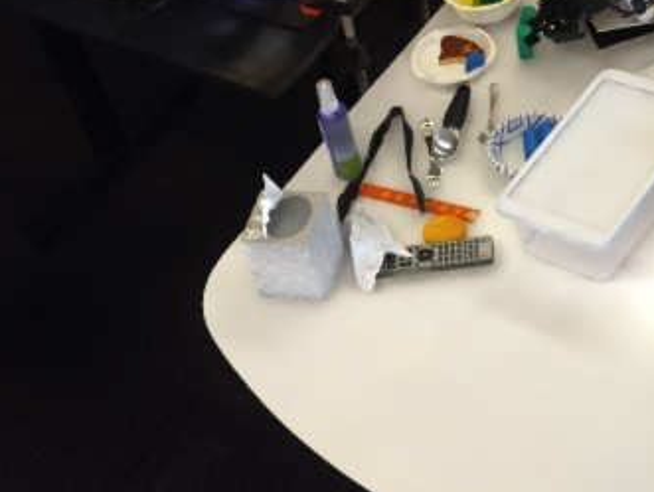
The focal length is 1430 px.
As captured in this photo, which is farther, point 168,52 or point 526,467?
point 168,52

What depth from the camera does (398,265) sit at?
7.326ft

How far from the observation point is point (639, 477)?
6.249 feet

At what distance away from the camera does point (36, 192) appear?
12.315ft

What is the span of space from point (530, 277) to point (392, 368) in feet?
0.846

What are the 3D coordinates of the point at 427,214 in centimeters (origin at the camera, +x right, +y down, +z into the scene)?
(16.3, -5.1, 232.5)

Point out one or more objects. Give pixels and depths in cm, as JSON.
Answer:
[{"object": "tissue box", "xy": [287, 226], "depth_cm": 219.6}]

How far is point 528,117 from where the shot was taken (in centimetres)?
236.9

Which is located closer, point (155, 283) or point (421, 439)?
point (421, 439)

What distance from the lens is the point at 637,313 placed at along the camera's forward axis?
2091mm

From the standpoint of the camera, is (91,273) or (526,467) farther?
(91,273)

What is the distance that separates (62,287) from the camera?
3488 mm

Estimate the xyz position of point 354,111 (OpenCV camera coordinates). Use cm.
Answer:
(4.9, -23.7, 253.7)

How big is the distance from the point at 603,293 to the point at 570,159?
0.210 meters

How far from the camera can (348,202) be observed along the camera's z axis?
2.377 metres

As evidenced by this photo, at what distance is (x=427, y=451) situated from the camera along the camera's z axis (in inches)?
79.15

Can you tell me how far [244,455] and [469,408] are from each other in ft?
3.481

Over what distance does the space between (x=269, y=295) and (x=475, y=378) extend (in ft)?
1.253
